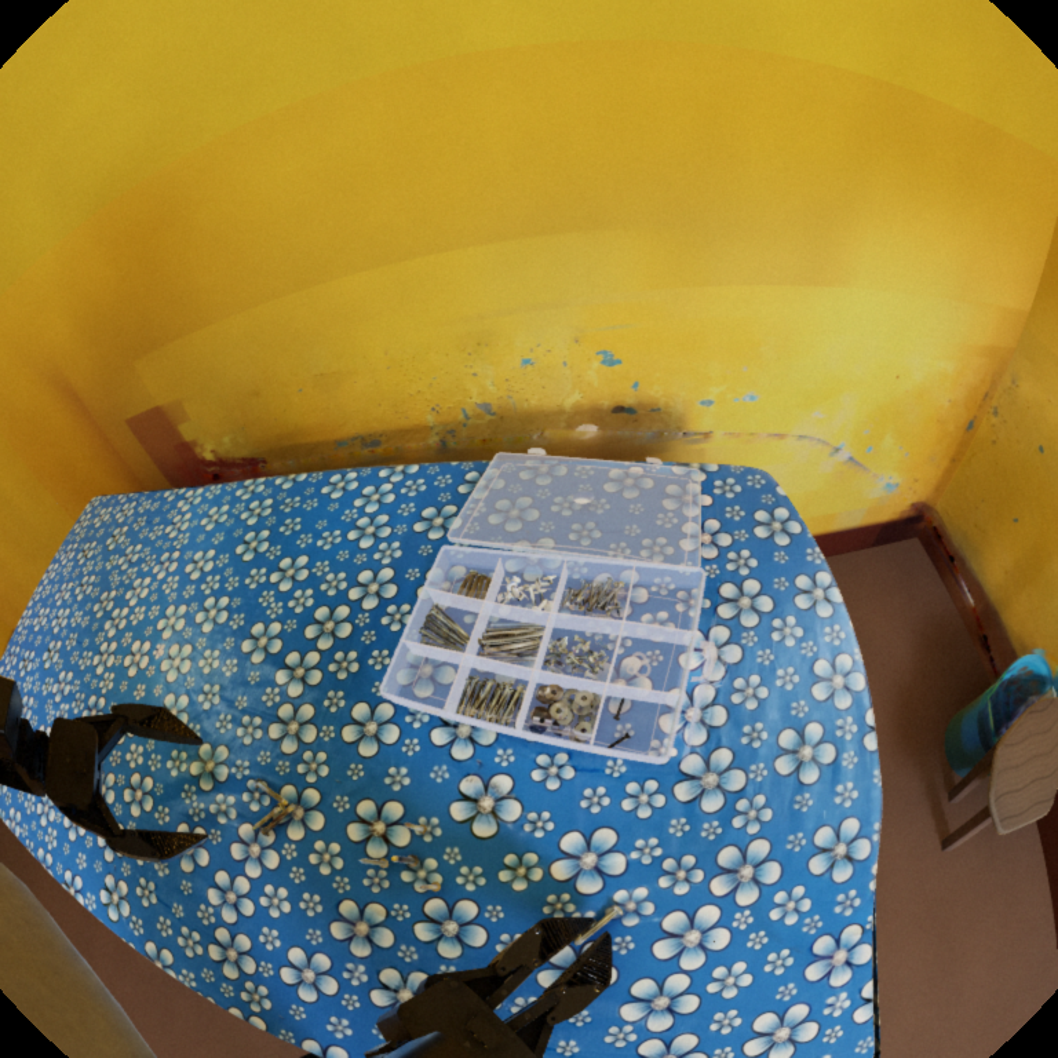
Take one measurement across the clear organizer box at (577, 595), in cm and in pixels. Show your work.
Physical size ≈ 28.7 cm
Opposite edges: (434, 563), (698, 622)
Size in pixels = sqrt((698 - 434)^2 + (622 - 563)^2) = 271 px
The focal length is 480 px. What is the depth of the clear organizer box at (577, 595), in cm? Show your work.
Distance from the camera = focal length * physical size / size in pixels = 480 * 28.7 / 271 = 50.8 cm
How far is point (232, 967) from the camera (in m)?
0.26
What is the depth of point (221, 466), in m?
0.85
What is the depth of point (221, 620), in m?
0.54
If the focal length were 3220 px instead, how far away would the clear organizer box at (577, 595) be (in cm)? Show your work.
Distance from the camera = focal length * physical size / size in pixels = 3220 * 28.7 / 271 = 341.0 cm
